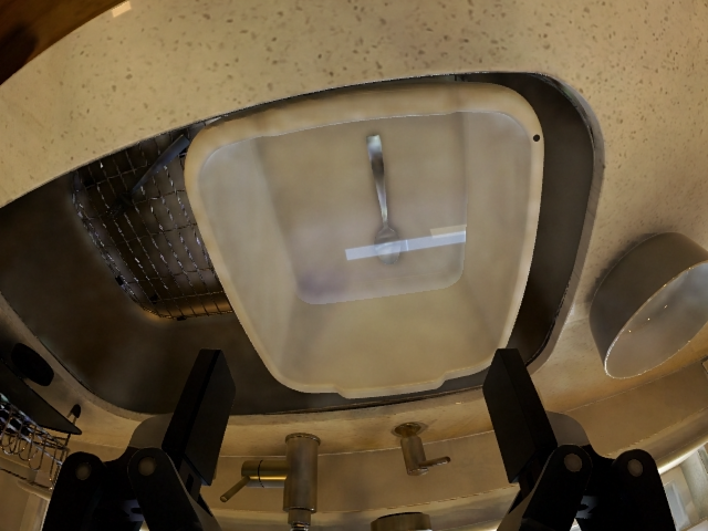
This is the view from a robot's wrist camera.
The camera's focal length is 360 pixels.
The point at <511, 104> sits 23.6 centimeters from the camera.
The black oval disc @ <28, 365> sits 34.8 centimeters from the camera.
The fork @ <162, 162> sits 42.8 centimeters from the camera.
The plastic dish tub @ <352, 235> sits 48.1 centimeters from the camera.
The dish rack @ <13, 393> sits 34.8 centimeters from the camera.
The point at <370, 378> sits 45.9 centimeters from the camera.
